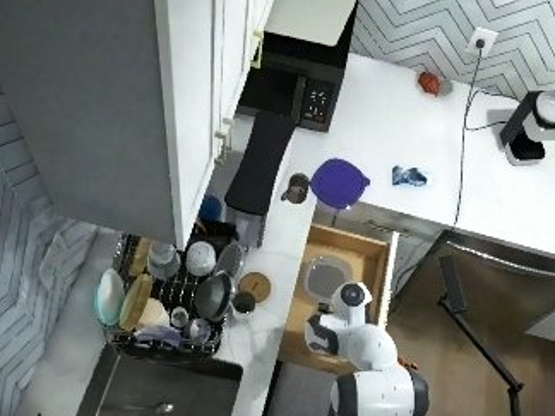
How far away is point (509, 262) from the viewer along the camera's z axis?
2.25 metres

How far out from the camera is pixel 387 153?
7.513ft

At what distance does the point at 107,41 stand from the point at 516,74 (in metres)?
1.78

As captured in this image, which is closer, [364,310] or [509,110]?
[364,310]

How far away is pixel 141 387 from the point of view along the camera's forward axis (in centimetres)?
207.3

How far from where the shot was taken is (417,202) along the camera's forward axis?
2.21 m

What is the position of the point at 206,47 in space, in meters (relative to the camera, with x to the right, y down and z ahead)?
(-0.137, -0.313, 1.265)

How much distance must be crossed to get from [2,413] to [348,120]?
4.657 feet

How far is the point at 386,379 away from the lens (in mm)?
1389

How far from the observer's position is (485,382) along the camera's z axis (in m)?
2.89

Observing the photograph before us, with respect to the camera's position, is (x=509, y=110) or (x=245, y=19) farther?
(x=509, y=110)

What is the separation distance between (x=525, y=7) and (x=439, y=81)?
0.46m

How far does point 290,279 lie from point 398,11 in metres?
1.03

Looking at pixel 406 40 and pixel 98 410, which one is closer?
pixel 98 410

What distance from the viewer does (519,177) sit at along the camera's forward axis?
90.54 inches

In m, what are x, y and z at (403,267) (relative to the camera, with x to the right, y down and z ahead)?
(0.514, 0.245, 2.594)

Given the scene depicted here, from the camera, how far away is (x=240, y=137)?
7.406ft
